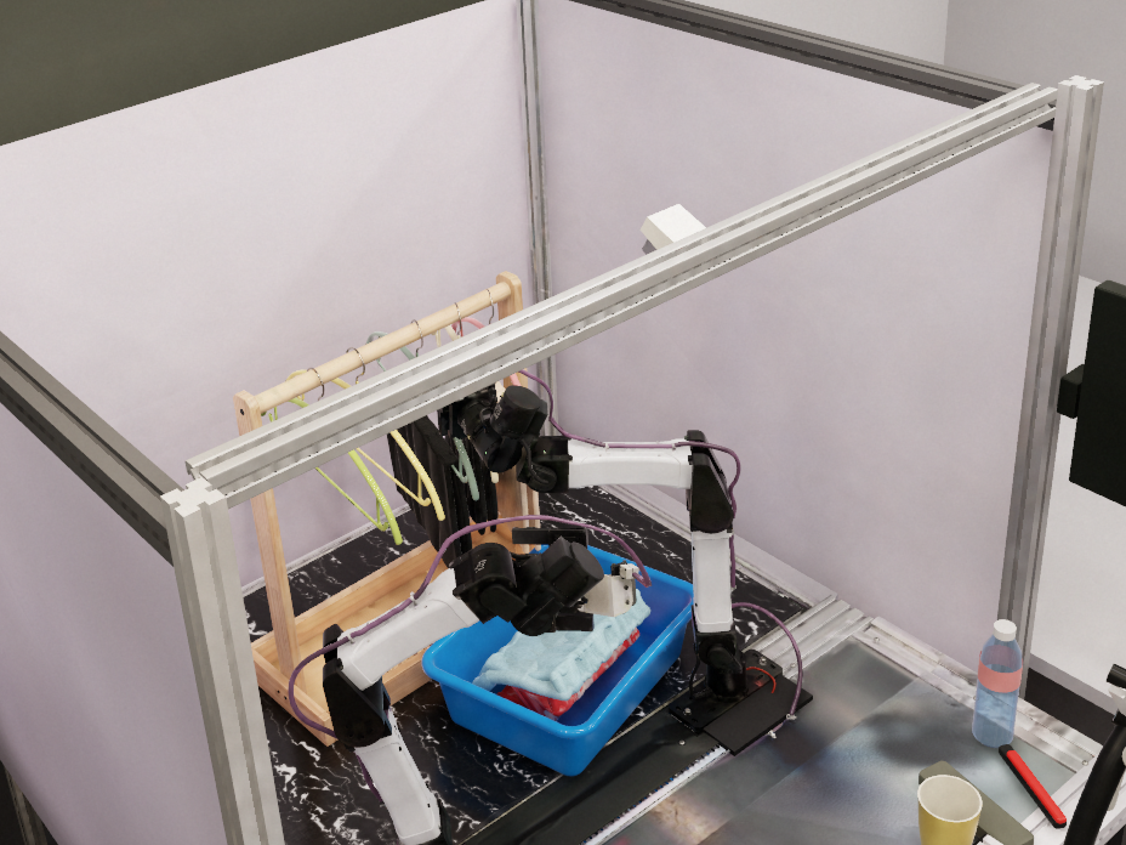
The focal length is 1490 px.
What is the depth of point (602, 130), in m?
2.703
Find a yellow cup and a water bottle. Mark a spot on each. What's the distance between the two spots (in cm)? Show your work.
Yellow cup: at (948, 816), depth ≈ 209.0 cm
Water bottle: at (997, 678), depth ≈ 217.4 cm
Offset in the image plane ≈ 19.8 cm
Depth offset = 217.4 − 209.0 = 8.4 cm
Distance = √(offset in the image plane² + depth offset²) = √(19.8² + 8.4²) = 21.5 cm
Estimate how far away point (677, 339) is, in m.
2.729
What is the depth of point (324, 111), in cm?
254.1
